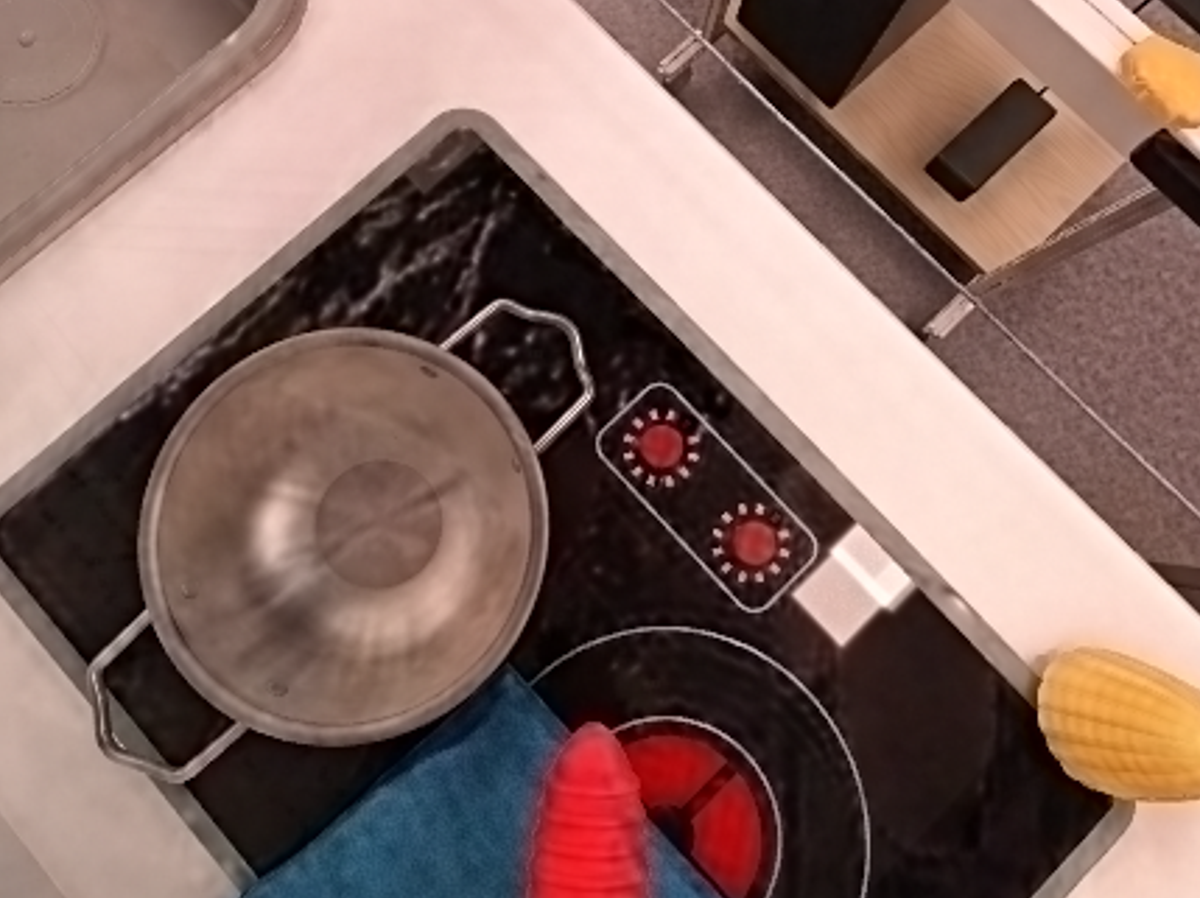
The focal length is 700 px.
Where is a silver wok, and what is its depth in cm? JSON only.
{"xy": [362, 490], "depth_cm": 19.6}
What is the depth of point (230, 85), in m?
0.215
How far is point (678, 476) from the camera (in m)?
0.198
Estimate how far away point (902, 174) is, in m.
0.800
